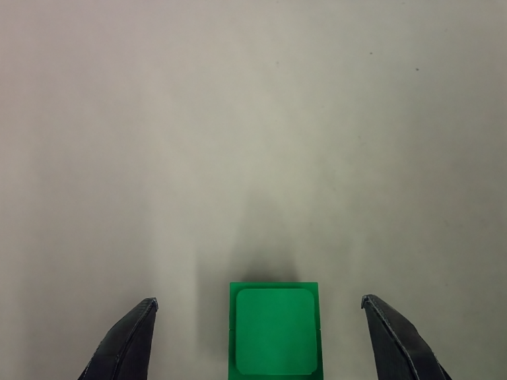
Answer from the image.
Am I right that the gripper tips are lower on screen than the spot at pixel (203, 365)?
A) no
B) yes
A)
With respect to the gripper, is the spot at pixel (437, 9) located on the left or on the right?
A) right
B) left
A)
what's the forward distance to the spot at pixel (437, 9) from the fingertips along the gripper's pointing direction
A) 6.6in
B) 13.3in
A)
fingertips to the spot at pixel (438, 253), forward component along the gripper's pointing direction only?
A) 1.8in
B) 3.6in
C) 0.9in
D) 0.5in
A)
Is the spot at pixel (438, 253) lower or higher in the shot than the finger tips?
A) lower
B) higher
B)
